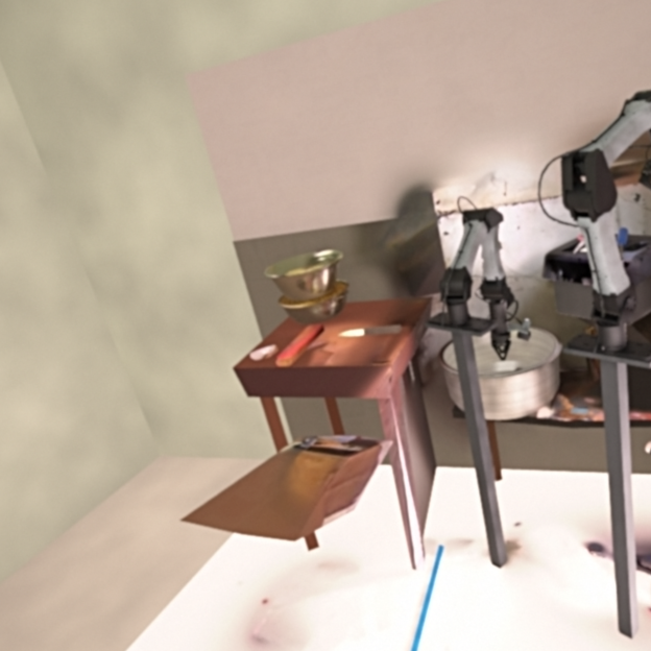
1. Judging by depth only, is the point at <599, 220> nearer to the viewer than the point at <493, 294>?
Yes
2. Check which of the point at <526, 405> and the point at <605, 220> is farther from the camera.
The point at <526, 405>
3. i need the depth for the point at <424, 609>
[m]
1.87 metres
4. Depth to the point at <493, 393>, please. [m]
1.87 metres
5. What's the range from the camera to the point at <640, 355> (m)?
1.24 metres
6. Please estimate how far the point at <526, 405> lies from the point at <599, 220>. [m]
0.86 metres
